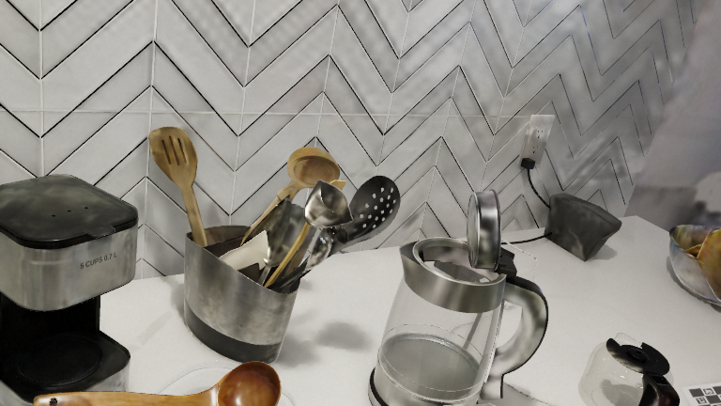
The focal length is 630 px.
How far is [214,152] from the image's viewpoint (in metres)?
1.037

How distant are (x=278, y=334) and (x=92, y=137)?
0.398m

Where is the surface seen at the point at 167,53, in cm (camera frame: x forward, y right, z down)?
(92.9, -28.6, -22.2)

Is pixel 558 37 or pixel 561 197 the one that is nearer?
pixel 558 37

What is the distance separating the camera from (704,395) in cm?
103.2

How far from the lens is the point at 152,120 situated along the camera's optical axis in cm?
96.0

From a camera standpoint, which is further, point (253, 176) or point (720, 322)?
point (720, 322)

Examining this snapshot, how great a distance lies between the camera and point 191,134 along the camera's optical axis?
1003 millimetres

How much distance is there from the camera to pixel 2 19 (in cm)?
80.2

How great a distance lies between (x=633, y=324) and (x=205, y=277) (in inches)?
33.09

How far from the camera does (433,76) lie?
1.213 meters

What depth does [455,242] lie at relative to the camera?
87.6cm

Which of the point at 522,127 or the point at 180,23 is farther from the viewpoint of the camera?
the point at 522,127

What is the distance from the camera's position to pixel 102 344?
2.738 ft

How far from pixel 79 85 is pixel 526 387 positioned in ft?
2.642

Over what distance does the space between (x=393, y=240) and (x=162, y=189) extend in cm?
52.3

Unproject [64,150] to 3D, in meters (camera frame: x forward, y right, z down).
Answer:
(0.910, -0.430, -0.076)
